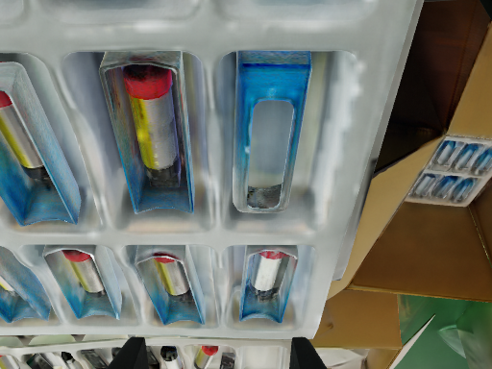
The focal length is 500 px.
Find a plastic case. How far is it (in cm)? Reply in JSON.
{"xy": [295, 67], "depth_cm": 17.0}
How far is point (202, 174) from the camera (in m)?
0.232
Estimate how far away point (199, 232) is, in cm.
23.4
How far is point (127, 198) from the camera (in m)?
0.239
